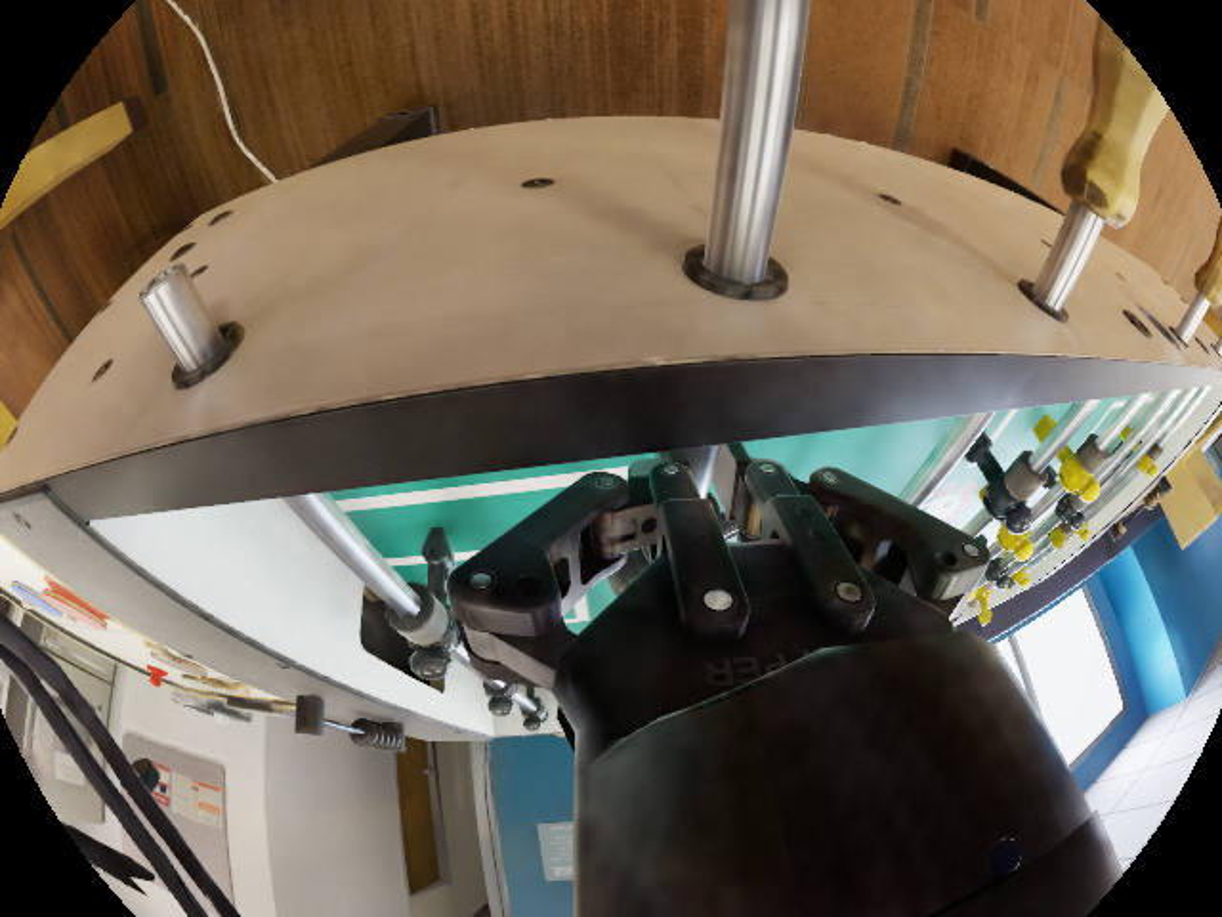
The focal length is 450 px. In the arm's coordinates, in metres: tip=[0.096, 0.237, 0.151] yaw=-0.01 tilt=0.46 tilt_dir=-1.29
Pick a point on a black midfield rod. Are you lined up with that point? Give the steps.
Black midfield rod: pixel (1018, 488)
Spot straight below the gripper: (654, 341)
Gap right in the picture ~ 0.284 m
Gap up in the picture ~ -0.078 m
Picture right, in the arm's axes = (cos(yaw), sin(yaw)) = (cos(-0.01), sin(-0.01)) = (1.000, -0.010)
Picture up, in the arm's axes = (-sin(yaw), cos(yaw)) = (0.010, 1.000)
Move = gap right * picture right + gap up * picture up = 0.284 * (1.000, -0.010) + (-0.078) * (0.010, 1.000) = (0.283, -0.081) m
Goal = tip + move = (0.096, 0.237) + (0.283, -0.081) = (0.379, 0.156) m
Distance to move = sqrt(0.283**2 + (-0.081)**2) = 0.294 m
Lined up (within 0.02 m)? 0.294 >= 0.02, so no
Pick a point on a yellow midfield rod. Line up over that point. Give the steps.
Yellow midfield rod: pixel (1068, 480)
Spot straight below the gripper: (654, 341)
Gap right in the picture ~ 0.432 m
Gap up in the picture ~ -0.111 m
Picture right, in the arm's axes = (cos(yaw), sin(yaw)) = (cos(-0.01), sin(-0.01)) = (1.000, -0.010)
Picture up, in the arm's axes = (-sin(yaw), cos(yaw)) = (0.010, 1.000)
Move = gap right * picture right + gap up * picture up = 0.432 * (1.000, -0.010) + (-0.111) * (0.010, 1.000) = (0.431, -0.115) m
Goal = tip + move = (0.096, 0.237) + (0.431, -0.115) = (0.527, 0.122) m
Distance to move = sqrt(0.431**2 + (-0.115)**2) = 0.446 m
Lined up already (within 0.02 m)? 0.446 >= 0.02, so no
